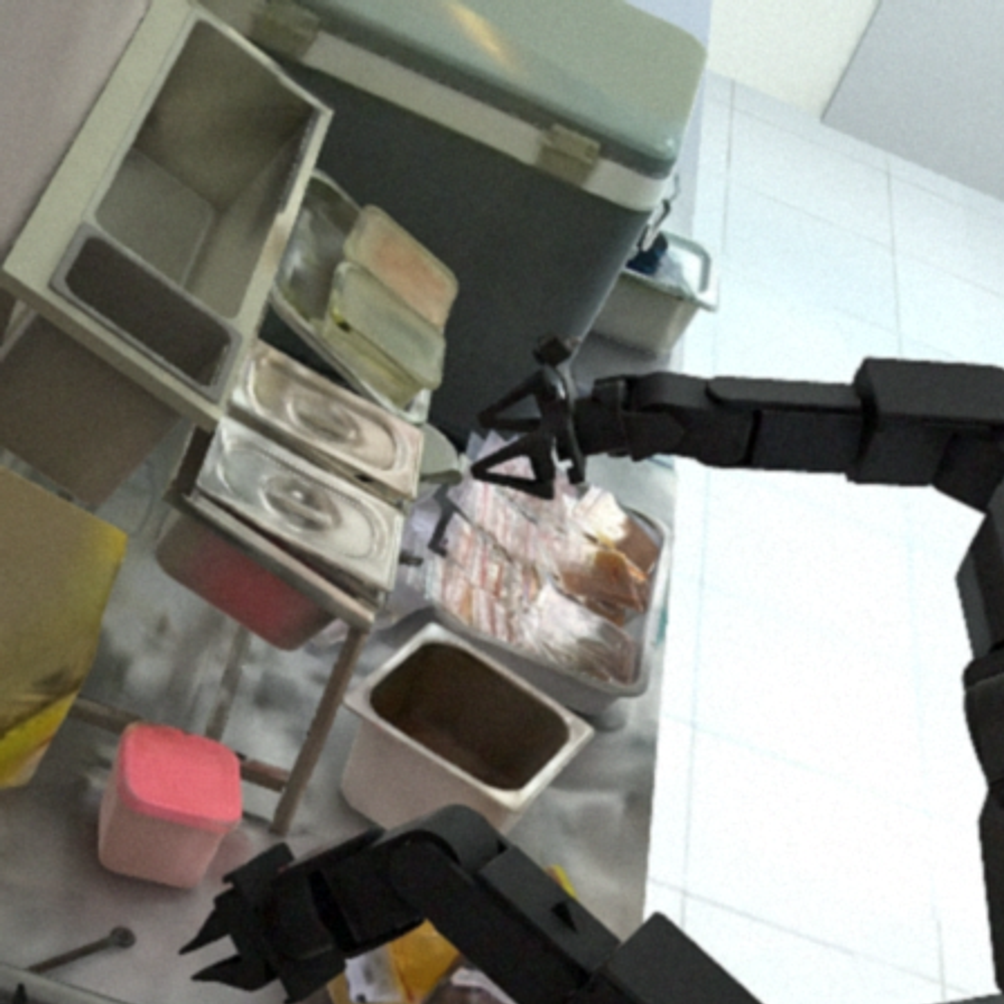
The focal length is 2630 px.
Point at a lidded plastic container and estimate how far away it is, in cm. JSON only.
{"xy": [420, 287], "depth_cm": 238.3}
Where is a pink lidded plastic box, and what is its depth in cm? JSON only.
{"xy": [128, 852], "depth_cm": 200.5}
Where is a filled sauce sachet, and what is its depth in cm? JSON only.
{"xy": [599, 651], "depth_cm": 243.3}
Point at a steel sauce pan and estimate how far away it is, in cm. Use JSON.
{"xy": [498, 722], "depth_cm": 225.9}
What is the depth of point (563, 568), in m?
2.51
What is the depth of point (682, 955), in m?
1.74
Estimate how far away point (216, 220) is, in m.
2.45
